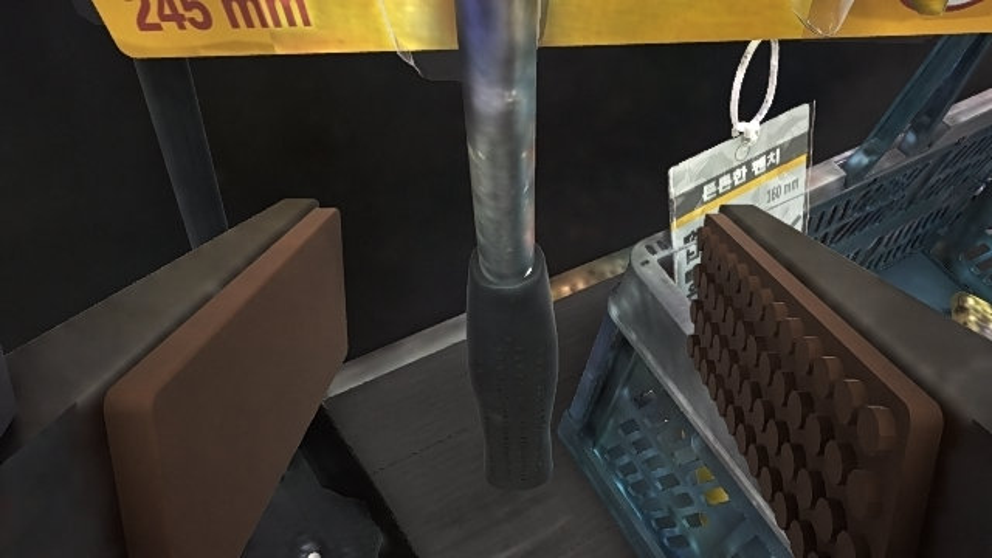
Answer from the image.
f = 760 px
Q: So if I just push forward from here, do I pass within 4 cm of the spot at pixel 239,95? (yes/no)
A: No
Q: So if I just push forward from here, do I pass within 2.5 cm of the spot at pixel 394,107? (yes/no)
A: No
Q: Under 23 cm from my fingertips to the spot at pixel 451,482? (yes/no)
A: No
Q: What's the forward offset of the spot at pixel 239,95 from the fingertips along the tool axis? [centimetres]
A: 15.1
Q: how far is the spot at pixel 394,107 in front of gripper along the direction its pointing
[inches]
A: 7.6
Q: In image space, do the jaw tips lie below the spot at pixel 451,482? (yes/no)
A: No
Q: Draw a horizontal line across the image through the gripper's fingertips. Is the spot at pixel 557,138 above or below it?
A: Above
